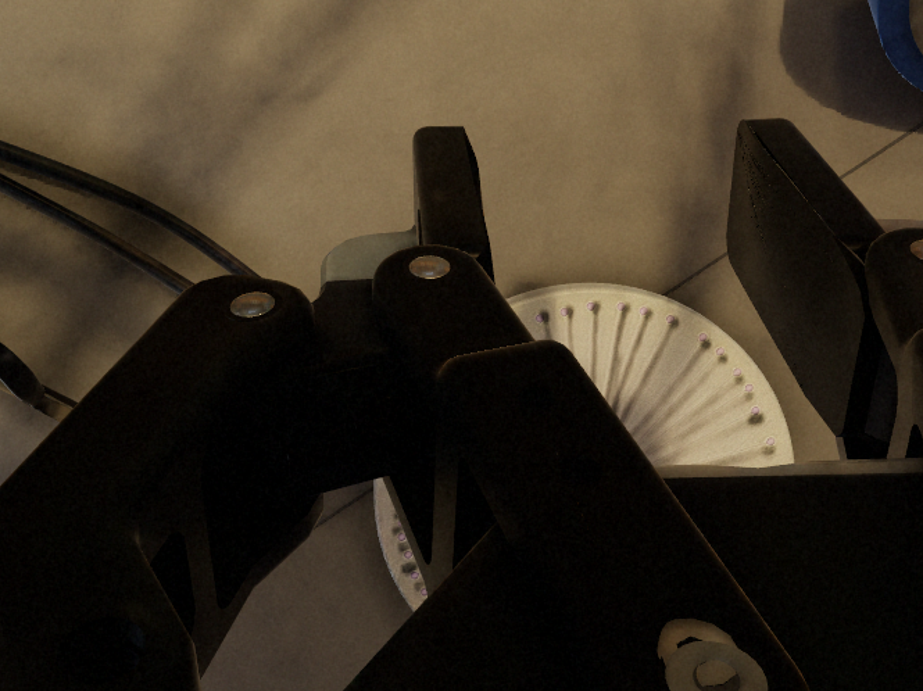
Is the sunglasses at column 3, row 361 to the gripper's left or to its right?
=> left
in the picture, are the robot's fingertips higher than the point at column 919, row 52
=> no
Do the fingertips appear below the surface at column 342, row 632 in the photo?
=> no
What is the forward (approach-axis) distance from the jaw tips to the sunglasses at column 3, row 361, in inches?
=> 2.5
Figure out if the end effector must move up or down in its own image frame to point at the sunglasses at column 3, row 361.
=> down
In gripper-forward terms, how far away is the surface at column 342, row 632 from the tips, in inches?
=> 3.0
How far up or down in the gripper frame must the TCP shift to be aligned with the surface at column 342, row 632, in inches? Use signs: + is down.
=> +6.5
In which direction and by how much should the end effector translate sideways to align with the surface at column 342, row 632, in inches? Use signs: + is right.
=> -1.5
